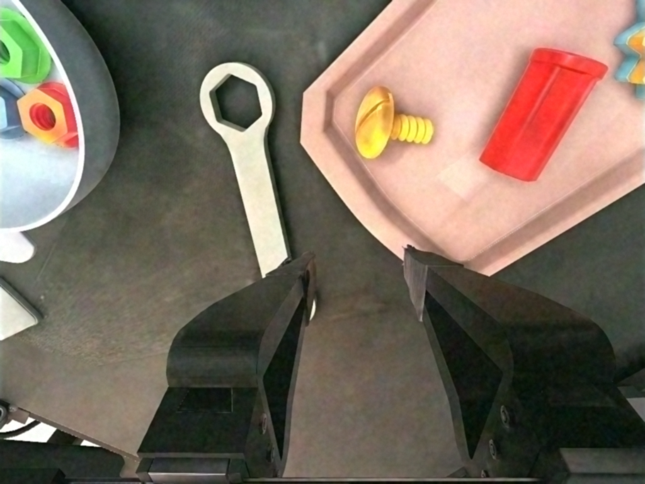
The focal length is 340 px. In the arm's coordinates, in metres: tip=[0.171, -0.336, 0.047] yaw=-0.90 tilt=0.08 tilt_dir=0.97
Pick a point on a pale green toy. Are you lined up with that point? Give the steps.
Pale green toy: at (259, 210)
Spot straight below the gripper: (358, 207)
Offset right in the image: about -0.057 m
Offset up in the image: about -0.002 m
Image right, in the arm's axes = (cos(yaw), sin(yaw)) = (cos(-0.90), sin(-0.90)) = (0.622, -0.783)
Image up, in the arm's axes = (-sin(yaw), cos(yaw)) = (0.783, 0.622)
Move = offset right * image right + offset up * image up = -0.057 * (0.622, -0.783) + (-0.002) * (0.783, 0.622) = (-0.037, 0.043) m
Goal = tip + move = (0.171, -0.336) + (-0.037, 0.043) = (0.134, -0.293) m
Distance to move = sqrt((-0.037)^2 + 0.043^2) = 0.057 m
Lined up (within 0.02 m)? 0.057 >= 0.02, so no
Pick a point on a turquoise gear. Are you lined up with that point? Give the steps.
Turquoise gear: at (627, 68)
Spot straight below the gripper: (358, 207)
Offset right in the image: about 0.121 m
Offset up in the image: about 0.065 m
Image right, in the arm's axes = (cos(yaw), sin(yaw)) = (cos(-0.90), sin(-0.90)) = (0.622, -0.783)
Image up, in the arm's axes = (-sin(yaw), cos(yaw)) = (0.783, 0.622)
Move = offset right * image right + offset up * image up = 0.121 * (0.622, -0.783) + 0.065 * (0.783, 0.622) = (0.126, -0.054) m
Goal = tip + move = (0.171, -0.336) + (0.126, -0.054) = (0.297, -0.390) m
Distance to move = sqrt(0.126^2 + (-0.054)^2) = 0.137 m
Lined up (within 0.02 m)? 0.137 >= 0.02, so no
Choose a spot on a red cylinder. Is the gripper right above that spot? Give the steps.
Red cylinder: at (539, 87)
Spot straight below the gripper: (358, 207)
Offset right in the image: about 0.076 m
Offset up in the image: about 0.060 m
Image right, in the arm's axes = (cos(yaw), sin(yaw)) = (cos(-0.90), sin(-0.90)) = (0.622, -0.783)
Image up, in the arm's axes = (-sin(yaw), cos(yaw)) = (0.783, 0.622)
Move = offset right * image right + offset up * image up = 0.076 * (0.622, -0.783) + 0.060 * (0.783, 0.622) = (0.094, -0.022) m
Goal = tip + move = (0.171, -0.336) + (0.094, -0.022) = (0.265, -0.358) m
Distance to move = sqrt(0.094^2 + (-0.022)^2) = 0.097 m
Lined up (within 0.02 m)? 0.097 >= 0.02, so no
